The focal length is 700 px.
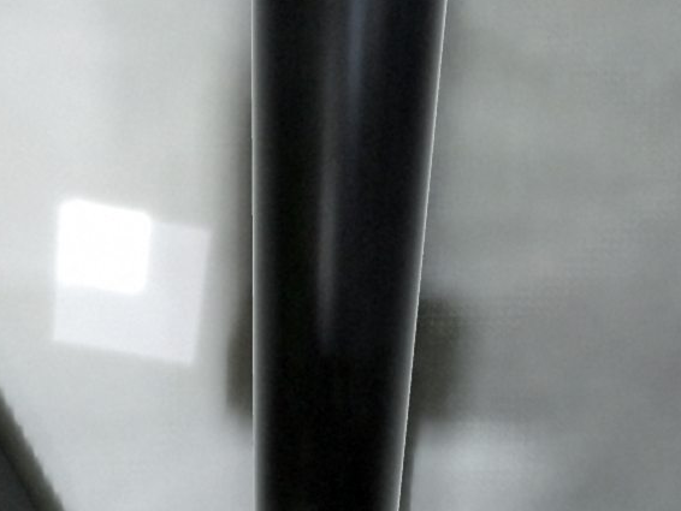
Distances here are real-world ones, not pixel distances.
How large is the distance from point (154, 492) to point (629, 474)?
4.02 inches

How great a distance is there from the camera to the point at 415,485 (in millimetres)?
150

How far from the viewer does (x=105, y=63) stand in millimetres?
119

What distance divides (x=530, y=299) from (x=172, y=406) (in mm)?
75

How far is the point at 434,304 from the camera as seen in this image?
13.6 centimetres

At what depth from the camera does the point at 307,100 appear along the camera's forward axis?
96 mm

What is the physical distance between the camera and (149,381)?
139 millimetres

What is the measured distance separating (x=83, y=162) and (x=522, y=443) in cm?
10.4

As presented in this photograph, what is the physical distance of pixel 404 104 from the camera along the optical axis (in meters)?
0.098

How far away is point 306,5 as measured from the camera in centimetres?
9.3

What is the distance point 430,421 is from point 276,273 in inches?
2.24

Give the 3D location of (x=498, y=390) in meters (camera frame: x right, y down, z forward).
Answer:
(0.032, 0.028, 0.143)

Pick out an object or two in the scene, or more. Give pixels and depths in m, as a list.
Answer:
- black support pole (314, 477): 0.115 m

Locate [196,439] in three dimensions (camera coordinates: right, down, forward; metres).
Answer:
(-0.031, 0.039, 0.144)

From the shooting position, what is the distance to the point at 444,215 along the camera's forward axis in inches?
5.14
